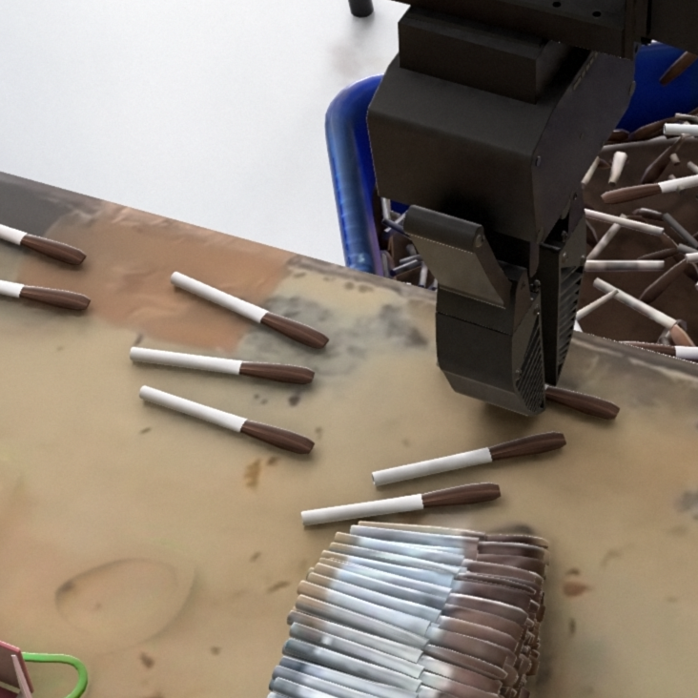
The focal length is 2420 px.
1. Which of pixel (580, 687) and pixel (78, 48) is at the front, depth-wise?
Pixel (580, 687).
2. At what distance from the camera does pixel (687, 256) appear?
Approximately 101.5 cm.
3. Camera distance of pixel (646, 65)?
Approximately 109.1 cm.
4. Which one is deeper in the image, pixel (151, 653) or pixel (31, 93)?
Pixel (31, 93).
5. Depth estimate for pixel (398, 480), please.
Approximately 80.6 cm.
